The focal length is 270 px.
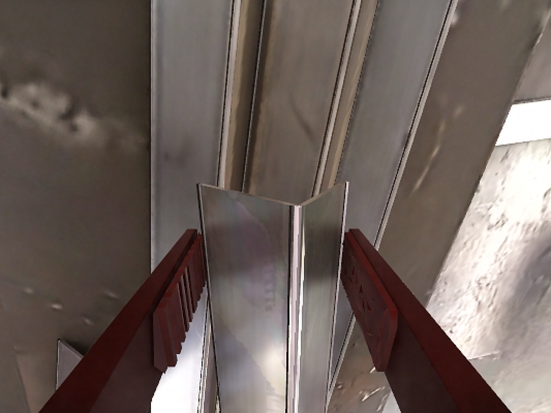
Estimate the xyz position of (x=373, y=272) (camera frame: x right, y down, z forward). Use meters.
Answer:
(0.029, 0.019, 0.079)

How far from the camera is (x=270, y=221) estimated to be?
0.080m

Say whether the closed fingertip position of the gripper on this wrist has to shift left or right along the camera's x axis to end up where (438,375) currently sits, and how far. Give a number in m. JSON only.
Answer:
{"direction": "right", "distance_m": 0.030}

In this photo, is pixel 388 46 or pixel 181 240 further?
pixel 388 46

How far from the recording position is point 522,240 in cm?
149.9

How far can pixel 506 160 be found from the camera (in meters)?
1.258

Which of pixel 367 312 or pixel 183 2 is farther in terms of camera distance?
pixel 183 2

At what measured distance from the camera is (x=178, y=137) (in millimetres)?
140

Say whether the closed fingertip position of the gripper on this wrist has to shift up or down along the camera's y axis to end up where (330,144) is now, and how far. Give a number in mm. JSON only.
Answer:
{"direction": "up", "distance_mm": 52}

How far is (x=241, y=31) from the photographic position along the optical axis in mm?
121

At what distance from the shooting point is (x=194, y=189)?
14.6 centimetres

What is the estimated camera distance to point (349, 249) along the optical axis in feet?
0.318

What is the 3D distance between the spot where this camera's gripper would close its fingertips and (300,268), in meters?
0.029

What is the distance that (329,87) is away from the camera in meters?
0.132

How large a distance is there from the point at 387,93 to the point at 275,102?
0.215 feet

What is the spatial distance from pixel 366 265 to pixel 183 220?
10.8 centimetres

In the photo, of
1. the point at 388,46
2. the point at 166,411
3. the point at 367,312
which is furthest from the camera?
the point at 166,411

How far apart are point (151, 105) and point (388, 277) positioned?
0.135 m

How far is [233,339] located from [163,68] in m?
0.129

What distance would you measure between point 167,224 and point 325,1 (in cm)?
14.0

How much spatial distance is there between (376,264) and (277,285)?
3.1 cm

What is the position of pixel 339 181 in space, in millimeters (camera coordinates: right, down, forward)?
(42, -17, 178)

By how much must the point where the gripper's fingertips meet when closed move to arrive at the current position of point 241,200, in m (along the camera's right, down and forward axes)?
(-0.010, -0.021, -0.024)

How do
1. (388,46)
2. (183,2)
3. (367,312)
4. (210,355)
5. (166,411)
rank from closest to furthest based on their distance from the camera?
(367,312), (183,2), (388,46), (210,355), (166,411)

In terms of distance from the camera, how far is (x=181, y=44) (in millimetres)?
126

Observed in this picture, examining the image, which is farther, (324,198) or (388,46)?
(388,46)

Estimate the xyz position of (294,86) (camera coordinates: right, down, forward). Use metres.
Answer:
(0.009, -0.062, 0.139)
